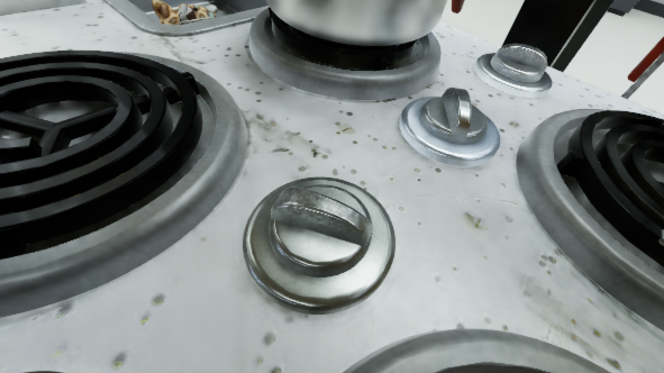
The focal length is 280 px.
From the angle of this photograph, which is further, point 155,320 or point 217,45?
point 217,45

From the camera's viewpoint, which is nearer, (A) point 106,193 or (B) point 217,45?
(A) point 106,193

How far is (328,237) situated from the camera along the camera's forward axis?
91 mm

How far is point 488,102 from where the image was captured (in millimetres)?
171

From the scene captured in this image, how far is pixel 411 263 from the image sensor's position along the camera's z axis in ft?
0.322

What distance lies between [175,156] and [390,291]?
90 millimetres

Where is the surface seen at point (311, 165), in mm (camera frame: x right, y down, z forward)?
(-8, -9, 127)

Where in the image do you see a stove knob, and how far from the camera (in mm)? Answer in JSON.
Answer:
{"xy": [306, 232], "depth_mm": 92}

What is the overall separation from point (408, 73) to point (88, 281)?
16.9cm

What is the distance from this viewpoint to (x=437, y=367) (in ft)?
0.224

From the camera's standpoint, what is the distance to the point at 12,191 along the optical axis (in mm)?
90

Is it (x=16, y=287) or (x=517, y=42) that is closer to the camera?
(x=16, y=287)

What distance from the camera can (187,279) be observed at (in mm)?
92

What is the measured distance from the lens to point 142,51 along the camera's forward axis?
0.182 metres

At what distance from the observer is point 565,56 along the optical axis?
111.3cm

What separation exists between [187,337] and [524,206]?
5.34 inches

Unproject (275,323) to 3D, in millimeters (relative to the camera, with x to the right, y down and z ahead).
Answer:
(-16, 41, 84)

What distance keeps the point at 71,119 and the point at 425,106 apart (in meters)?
0.154
